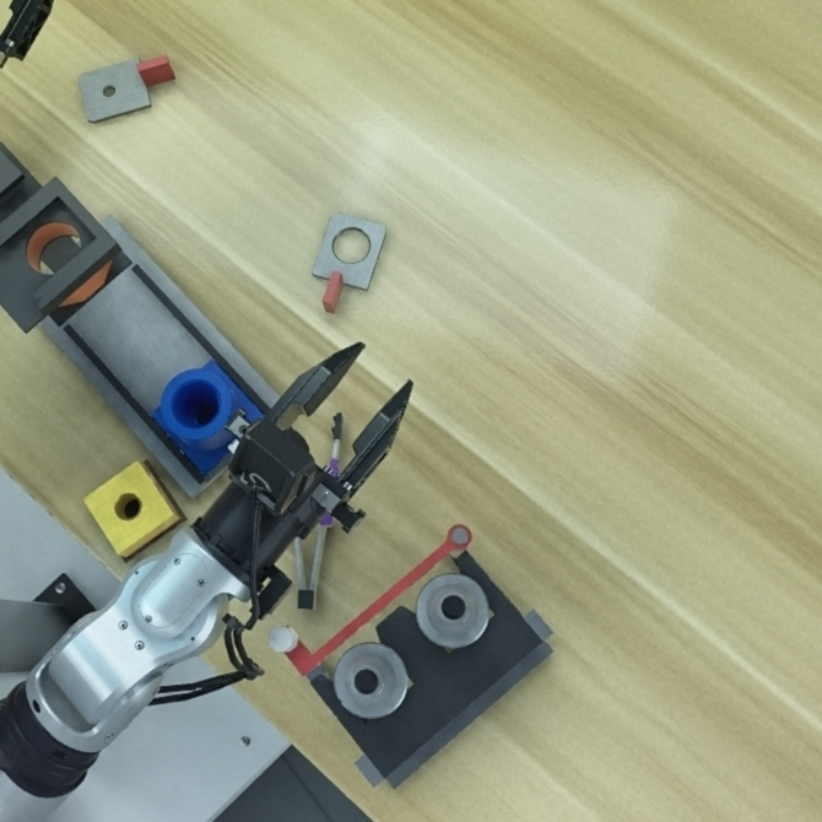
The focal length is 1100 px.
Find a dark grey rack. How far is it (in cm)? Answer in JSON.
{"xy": [428, 710], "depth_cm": 65.3}
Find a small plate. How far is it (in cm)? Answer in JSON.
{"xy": [126, 80], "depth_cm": 88.4}
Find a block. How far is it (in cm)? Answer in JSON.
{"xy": [125, 523], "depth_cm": 77.5}
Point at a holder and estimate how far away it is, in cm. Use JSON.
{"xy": [374, 670], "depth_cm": 62.3}
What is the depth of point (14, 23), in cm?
72.8
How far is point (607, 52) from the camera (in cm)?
85.2
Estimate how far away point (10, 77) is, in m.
0.902
